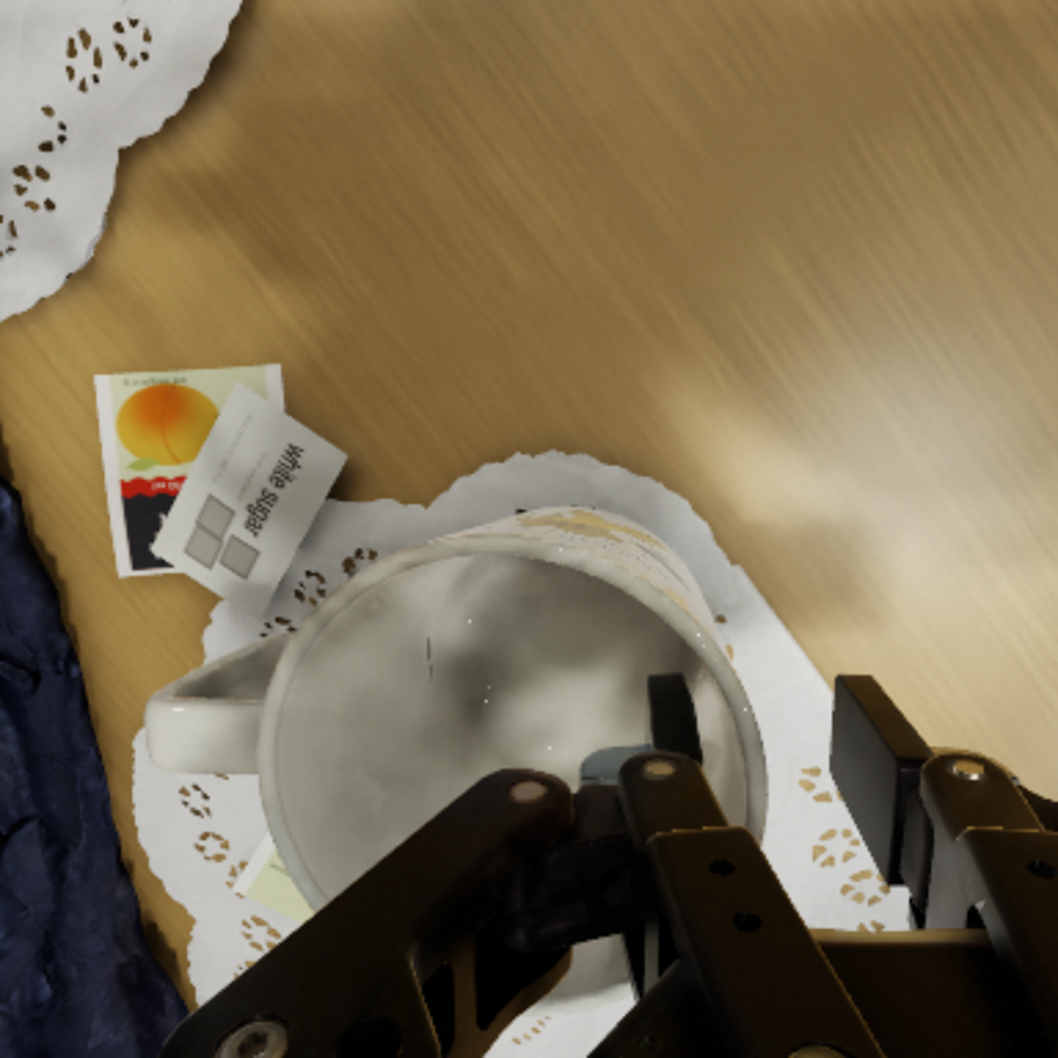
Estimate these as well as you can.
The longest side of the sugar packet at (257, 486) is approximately 56 millimetres.
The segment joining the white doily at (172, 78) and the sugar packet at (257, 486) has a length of 106 millimetres.
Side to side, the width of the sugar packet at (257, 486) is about 37 millimetres.
